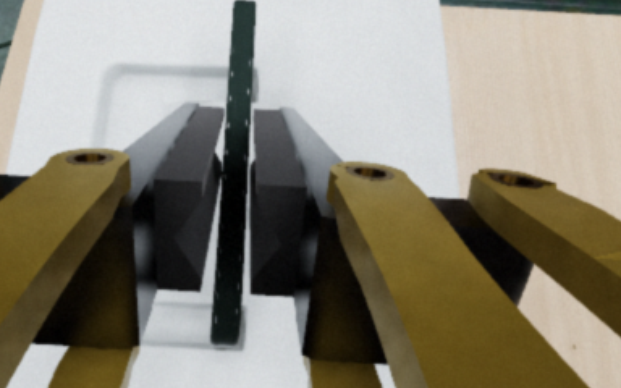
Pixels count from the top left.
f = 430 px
The point at column 261, row 199 has a depth from the camera of 0.067 m.
The estimated depth of the point at column 270, row 112 from the camera is 0.125 m.
As the crow flies, the point at column 141, row 147 to the point at column 536, row 115 is 0.400 m.
The point at column 141, row 147 appears at a camera distance of 0.075 m.
From the camera's viewpoint, the closer of the point at column 558, row 346 and the point at column 536, row 115 is the point at column 558, row 346.
The distance from the camera to the point at column 283, row 170 is 0.074 m.
From where the picture was taken, the point at column 160, row 371 is about 0.132 m away.
